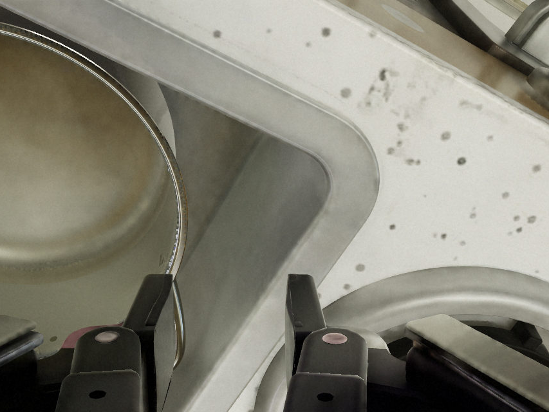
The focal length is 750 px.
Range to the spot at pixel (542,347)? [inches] Roughly 9.9 inches.
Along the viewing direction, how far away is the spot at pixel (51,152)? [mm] Roughly 288 millimetres.
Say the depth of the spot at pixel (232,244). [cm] Roughly 28.3 centimetres.
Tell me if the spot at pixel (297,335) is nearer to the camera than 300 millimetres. Yes.
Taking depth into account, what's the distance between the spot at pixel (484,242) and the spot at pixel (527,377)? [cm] Roughly 13.4 centimetres.
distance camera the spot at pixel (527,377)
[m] Roughly 0.116 metres.
